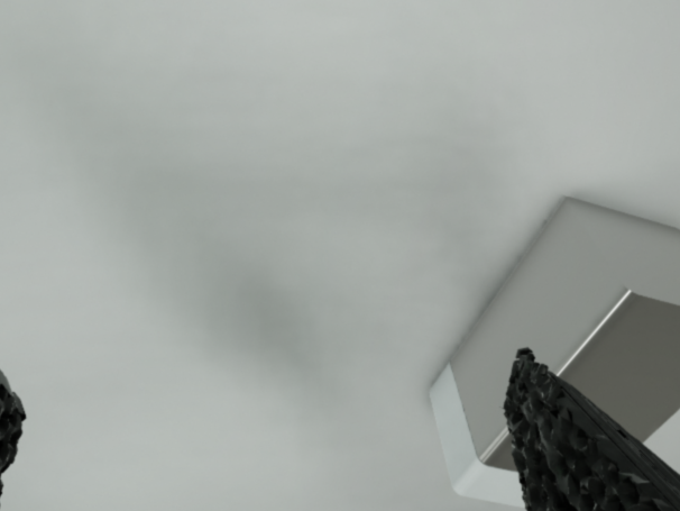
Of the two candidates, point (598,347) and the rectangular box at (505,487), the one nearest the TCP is point (598,347).
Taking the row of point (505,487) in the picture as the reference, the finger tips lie above it.
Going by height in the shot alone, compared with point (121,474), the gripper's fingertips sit higher.
